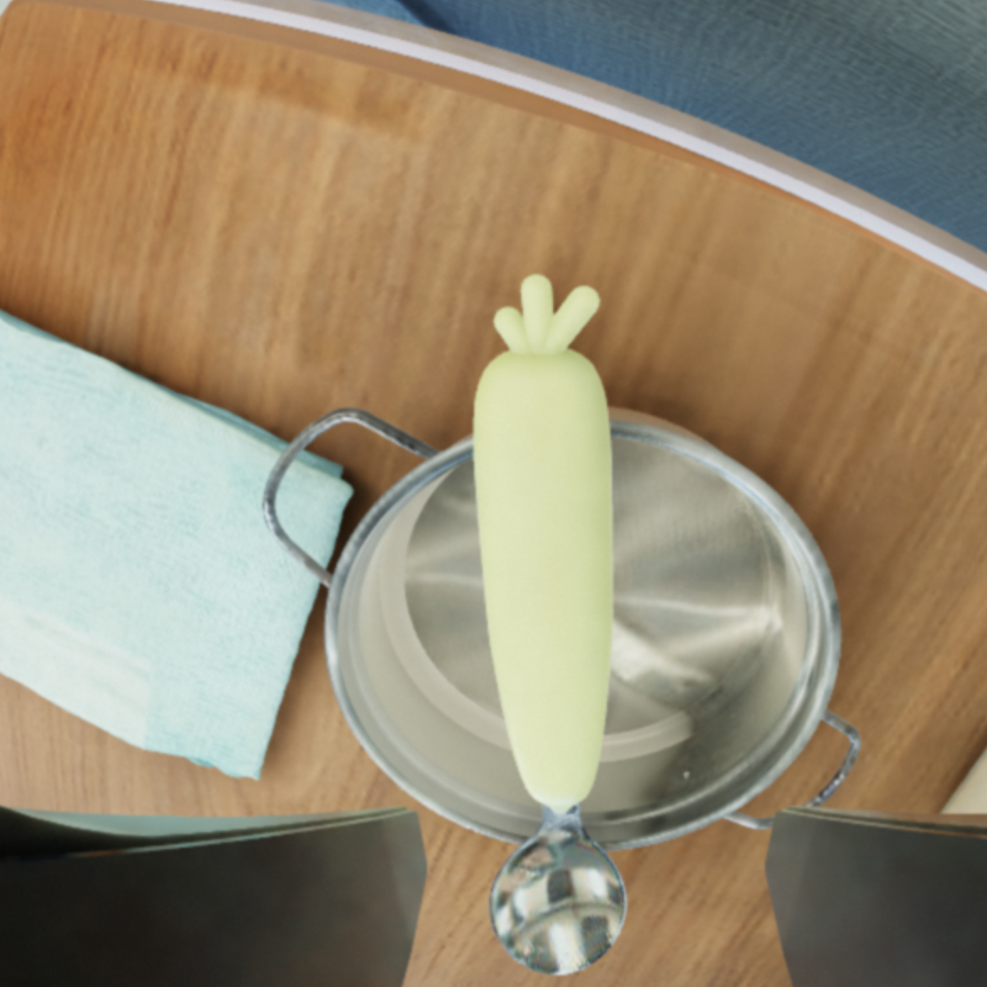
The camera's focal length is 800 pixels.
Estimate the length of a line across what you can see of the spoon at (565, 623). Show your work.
Actual span ≈ 2.1 cm
Endpoints: (487, 626), (612, 622)
Apparent span = sqrt((612 - 487)^2 + (626 - 622)^2) = 125 px
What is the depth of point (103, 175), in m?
0.142
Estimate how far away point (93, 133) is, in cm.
13.8
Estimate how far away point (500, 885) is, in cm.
16.4
